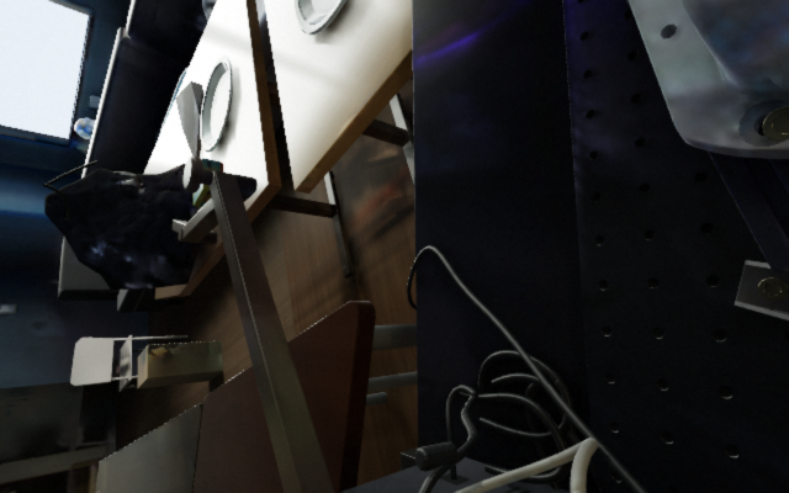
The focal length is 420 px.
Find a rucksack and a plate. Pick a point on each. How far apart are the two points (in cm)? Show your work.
Rucksack: pixel (130, 232), depth ≈ 107.9 cm
Plate: pixel (223, 86), depth ≈ 116.3 cm
Gap in the image plane ≈ 45.3 cm
Depth gap = 116.3 − 107.9 = 8.4 cm
Distance = √(gap in the image plane² + depth gap²) = √(45.3² + 8.4²) = 46.1 cm
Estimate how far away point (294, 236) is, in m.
2.366
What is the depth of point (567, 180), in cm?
27.3
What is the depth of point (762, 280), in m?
0.186
